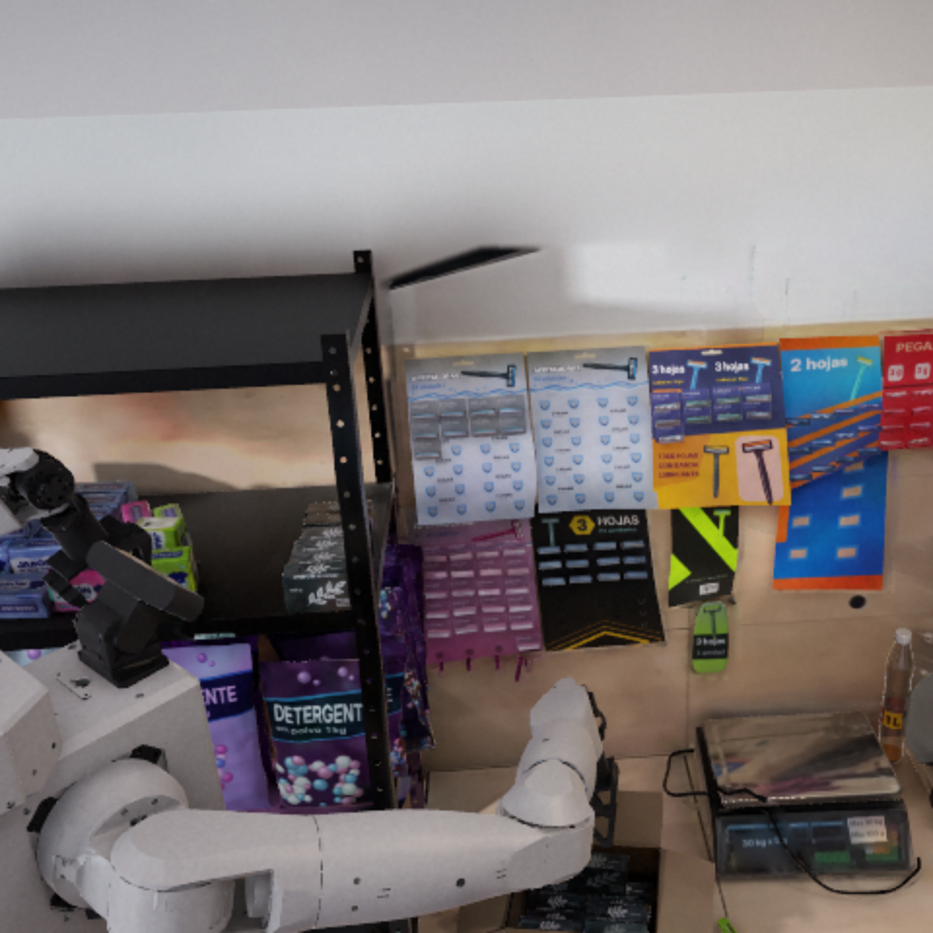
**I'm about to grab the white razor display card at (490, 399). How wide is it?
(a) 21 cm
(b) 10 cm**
(a) 21 cm

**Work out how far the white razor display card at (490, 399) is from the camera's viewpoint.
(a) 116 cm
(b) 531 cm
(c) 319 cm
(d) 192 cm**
(d) 192 cm

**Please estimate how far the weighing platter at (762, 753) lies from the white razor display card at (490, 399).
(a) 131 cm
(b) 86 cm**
(b) 86 cm

